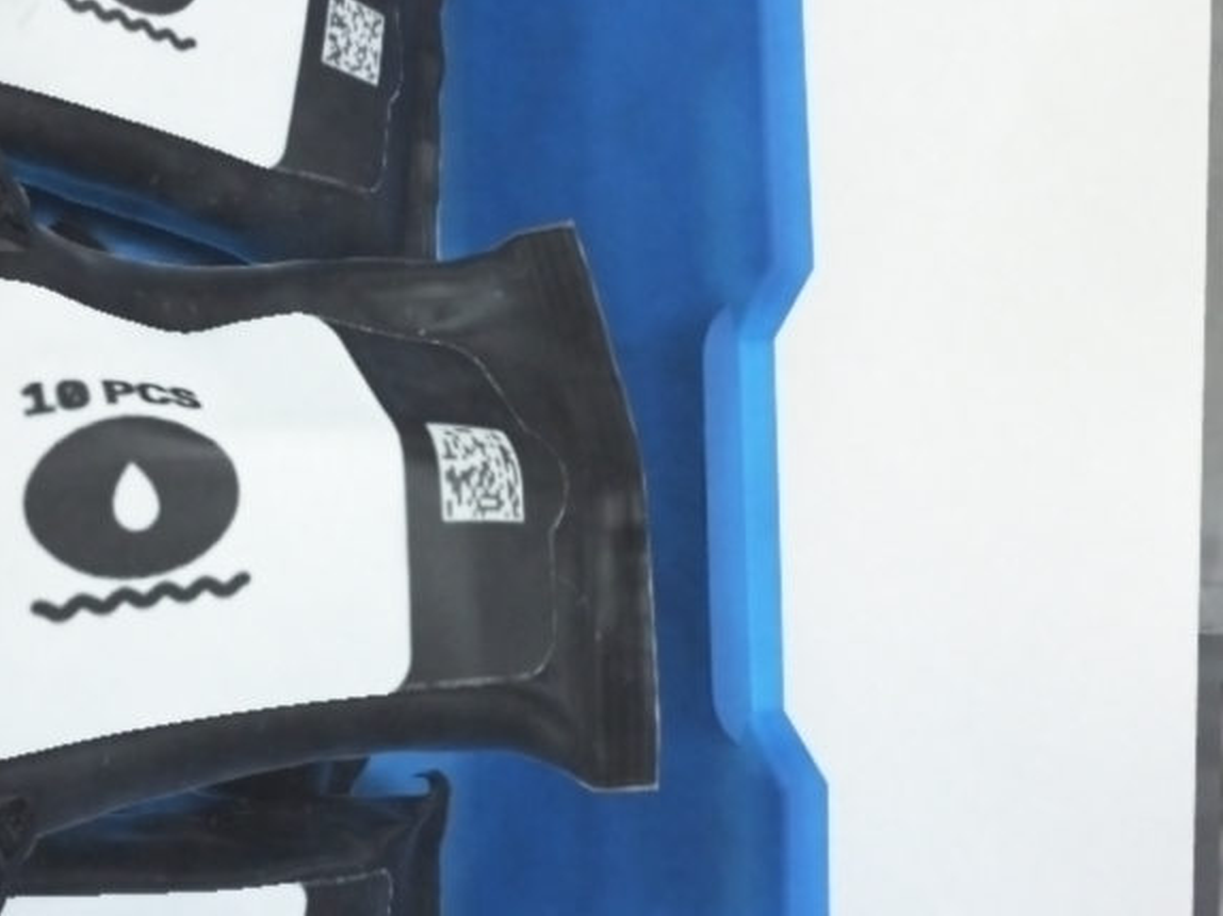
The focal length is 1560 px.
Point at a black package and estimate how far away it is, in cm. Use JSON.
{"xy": [94, 454], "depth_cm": 17.4}
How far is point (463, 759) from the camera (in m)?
0.319
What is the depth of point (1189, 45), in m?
0.491
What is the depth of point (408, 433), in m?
0.194
